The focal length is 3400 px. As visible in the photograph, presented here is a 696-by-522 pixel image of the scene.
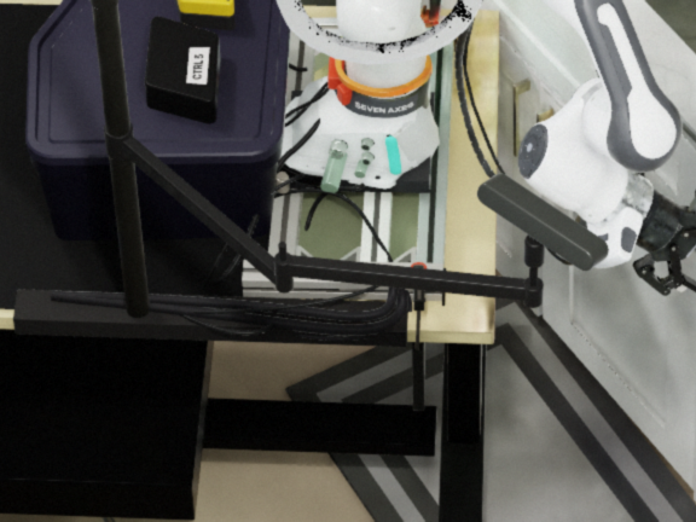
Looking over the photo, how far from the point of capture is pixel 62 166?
15.048 ft

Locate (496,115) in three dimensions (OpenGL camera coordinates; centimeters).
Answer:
(21.3, 20.9, -487.9)

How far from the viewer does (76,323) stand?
4648 millimetres

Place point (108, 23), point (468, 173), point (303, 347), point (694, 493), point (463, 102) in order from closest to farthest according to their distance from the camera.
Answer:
point (108, 23) < point (463, 102) < point (468, 173) < point (694, 493) < point (303, 347)

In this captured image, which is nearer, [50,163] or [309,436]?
[50,163]

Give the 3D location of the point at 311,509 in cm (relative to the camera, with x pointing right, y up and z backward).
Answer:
(-5.8, -39.3, -537.0)

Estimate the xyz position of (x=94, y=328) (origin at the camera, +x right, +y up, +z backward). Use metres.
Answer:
(-0.347, -0.092, -4.654)

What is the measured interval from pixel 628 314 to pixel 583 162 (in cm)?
85.1

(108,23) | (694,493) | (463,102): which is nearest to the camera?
(108,23)

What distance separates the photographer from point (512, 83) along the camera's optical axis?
16.781ft

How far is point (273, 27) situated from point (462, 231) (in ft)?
1.271

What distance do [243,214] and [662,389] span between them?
803 millimetres

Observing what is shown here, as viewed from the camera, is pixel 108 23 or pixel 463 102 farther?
pixel 463 102

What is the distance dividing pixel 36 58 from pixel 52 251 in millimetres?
271

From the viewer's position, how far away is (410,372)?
552.9cm

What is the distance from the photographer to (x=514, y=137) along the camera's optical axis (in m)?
5.109

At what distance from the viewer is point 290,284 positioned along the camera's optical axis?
4.223 meters

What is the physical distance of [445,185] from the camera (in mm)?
4744

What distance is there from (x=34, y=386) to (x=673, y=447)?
989 mm

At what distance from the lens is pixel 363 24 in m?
4.432

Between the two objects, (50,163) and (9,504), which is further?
(9,504)

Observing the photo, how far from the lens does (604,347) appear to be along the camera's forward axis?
525.6cm

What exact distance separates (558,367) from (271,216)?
948mm
